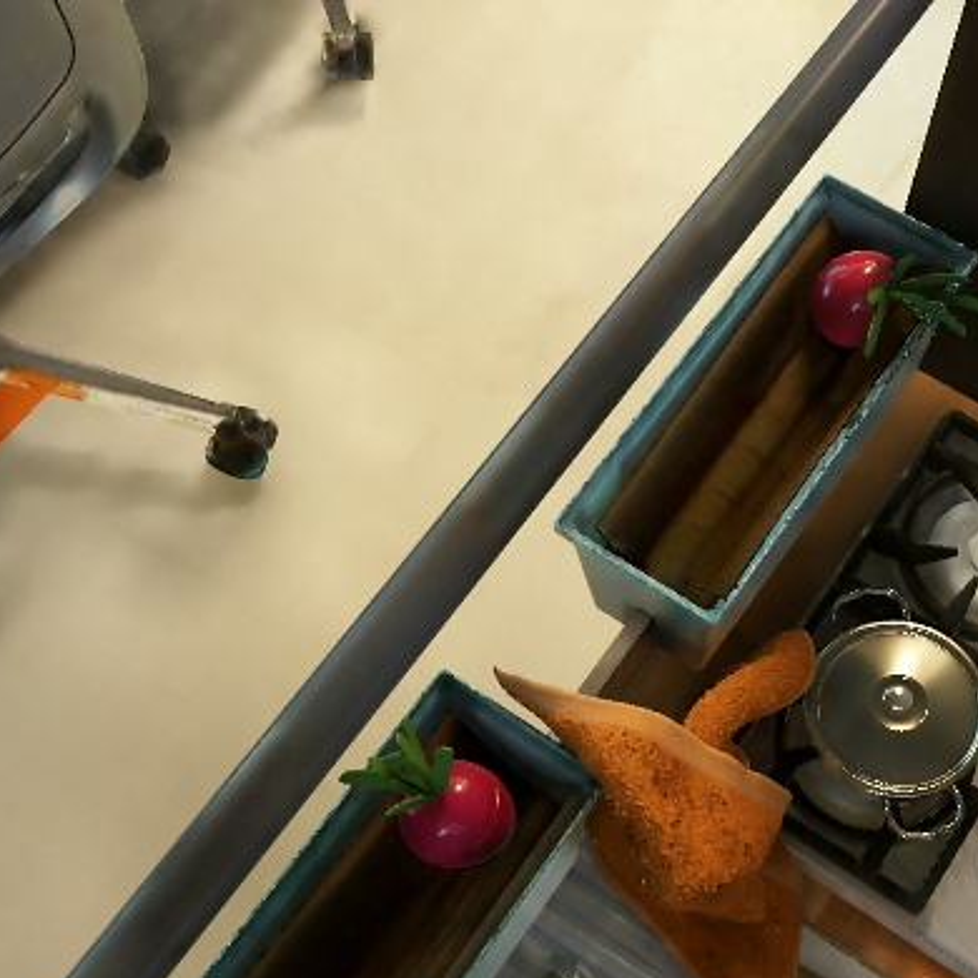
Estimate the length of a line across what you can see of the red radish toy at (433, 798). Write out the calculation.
Physical size ≈ 4.5 cm
Endpoints: (401, 832), (469, 762)
Size in pixels = √((469 − 401)² + (832 − 762)²) = 98 px
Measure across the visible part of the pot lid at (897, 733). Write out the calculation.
Physical size ≈ 9.9 cm
Endpoints: (897, 620), (897, 796)
Size in pixels = 796 − 620 = 176 px
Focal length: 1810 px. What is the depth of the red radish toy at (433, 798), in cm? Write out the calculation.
Distance from the camera = focal length × physical size / size in pixels = 1810 × 4.5 / 98 = 83.1 cm
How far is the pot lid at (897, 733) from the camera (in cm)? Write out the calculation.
Distance from the camera = focal length × physical size / size in pixels = 1810 × 9.9 / 176 = 101.8 cm
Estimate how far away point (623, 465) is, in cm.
93.9
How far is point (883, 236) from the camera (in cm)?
100.6
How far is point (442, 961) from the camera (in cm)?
86.1
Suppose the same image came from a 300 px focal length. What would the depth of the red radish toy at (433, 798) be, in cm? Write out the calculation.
Distance from the camera = focal length × physical size / size in pixels = 300 × 4.5 / 98 = 13.8 cm
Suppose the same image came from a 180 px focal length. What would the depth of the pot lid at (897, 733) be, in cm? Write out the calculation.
Distance from the camera = focal length × physical size / size in pixels = 180 × 9.9 / 176 = 10.1 cm
